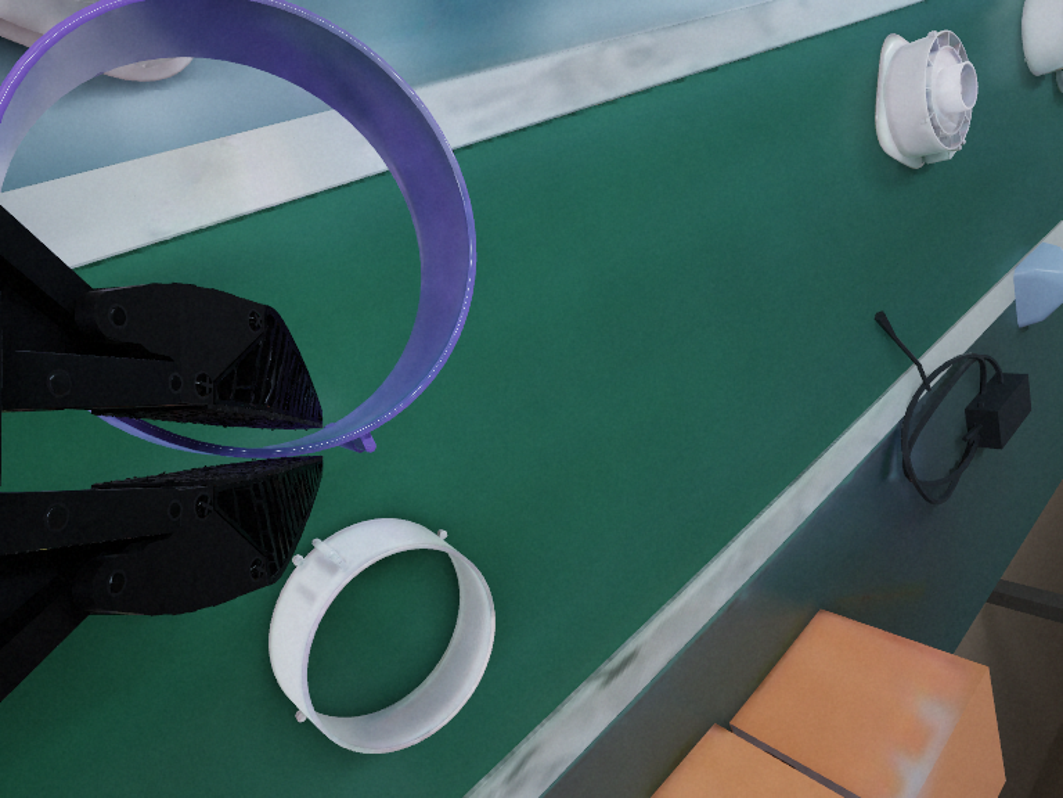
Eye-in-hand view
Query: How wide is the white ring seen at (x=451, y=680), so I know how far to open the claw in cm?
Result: 13.2 cm
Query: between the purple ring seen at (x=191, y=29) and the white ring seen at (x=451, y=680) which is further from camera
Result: the white ring
